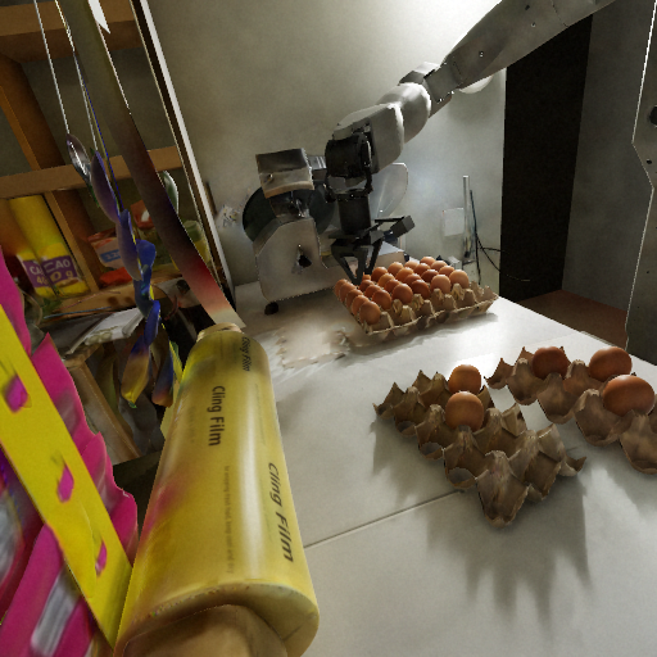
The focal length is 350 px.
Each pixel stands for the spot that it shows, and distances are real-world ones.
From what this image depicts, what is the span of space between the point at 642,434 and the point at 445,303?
0.397 metres

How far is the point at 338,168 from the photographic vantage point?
23.45 inches

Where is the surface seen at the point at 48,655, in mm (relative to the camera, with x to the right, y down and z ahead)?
(-130, 152, 165)

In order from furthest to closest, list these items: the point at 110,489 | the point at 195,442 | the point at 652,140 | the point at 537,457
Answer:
1. the point at 652,140
2. the point at 537,457
3. the point at 195,442
4. the point at 110,489

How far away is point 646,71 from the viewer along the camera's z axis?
1.634 feet

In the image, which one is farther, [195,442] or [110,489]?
[195,442]

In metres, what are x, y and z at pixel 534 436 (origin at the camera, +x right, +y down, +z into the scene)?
(0.214, 0.113, 0.368)

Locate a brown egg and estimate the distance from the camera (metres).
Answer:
(622, 366), 0.440 metres

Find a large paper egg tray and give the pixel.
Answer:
[461,303]

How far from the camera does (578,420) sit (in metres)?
0.416

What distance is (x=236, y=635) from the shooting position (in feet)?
0.606

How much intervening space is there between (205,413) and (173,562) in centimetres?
14.4

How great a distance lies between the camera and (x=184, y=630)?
0.183 meters

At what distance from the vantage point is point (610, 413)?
1.340ft

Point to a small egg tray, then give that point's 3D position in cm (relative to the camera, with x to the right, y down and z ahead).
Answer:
[522, 465], at (20.6, 14.4, 37.5)

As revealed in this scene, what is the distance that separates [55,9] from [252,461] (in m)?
1.045

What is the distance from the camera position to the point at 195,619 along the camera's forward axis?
18.7 centimetres

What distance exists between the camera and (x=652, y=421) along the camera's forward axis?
0.394 metres

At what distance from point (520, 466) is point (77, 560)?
0.383m

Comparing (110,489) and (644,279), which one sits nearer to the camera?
(110,489)
